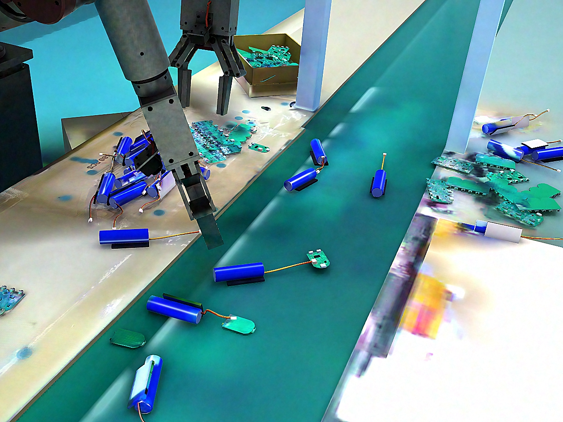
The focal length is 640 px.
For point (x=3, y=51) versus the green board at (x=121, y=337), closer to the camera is the green board at (x=121, y=337).
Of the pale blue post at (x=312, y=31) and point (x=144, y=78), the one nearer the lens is point (x=144, y=78).
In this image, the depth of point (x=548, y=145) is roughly 127 cm.
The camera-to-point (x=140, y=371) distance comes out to 71 cm.
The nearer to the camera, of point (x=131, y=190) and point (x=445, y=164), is point (x=131, y=190).
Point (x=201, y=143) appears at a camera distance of 120 cm.
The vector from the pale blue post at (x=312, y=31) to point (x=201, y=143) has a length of 32 cm.
